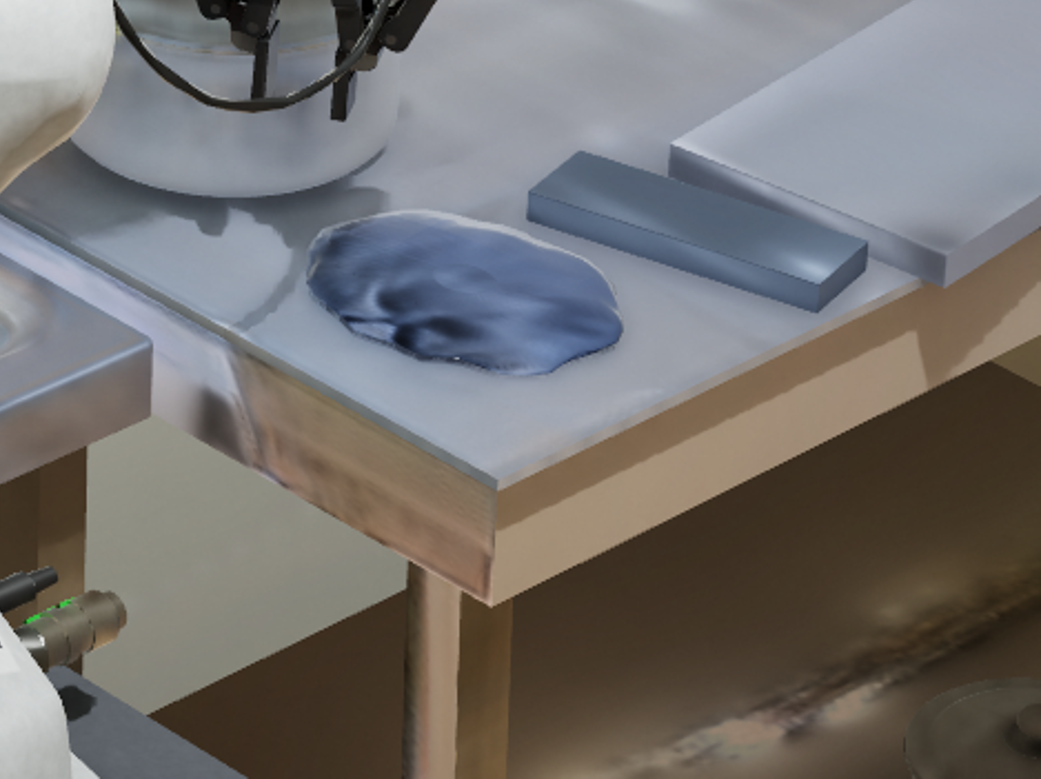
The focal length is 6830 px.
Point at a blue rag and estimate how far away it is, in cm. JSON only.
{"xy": [378, 271], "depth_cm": 318.4}
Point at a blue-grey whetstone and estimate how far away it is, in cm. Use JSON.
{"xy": [784, 254], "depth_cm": 319.1}
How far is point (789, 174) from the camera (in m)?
3.255
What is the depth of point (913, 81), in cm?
334.2
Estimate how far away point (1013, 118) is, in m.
3.310
